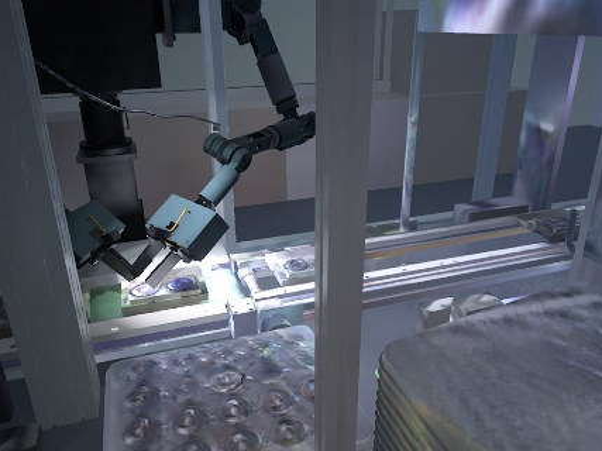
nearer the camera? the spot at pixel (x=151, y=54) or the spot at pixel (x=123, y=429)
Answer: spot at pixel (x=123, y=429)
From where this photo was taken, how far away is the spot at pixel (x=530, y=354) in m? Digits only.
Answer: 0.523
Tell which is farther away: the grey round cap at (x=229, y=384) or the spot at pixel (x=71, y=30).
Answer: spot at pixel (x=71, y=30)
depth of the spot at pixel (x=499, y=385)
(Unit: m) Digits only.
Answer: 0.479
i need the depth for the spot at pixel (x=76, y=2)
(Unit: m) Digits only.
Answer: 1.103
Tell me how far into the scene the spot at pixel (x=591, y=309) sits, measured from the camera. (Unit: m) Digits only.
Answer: 0.603
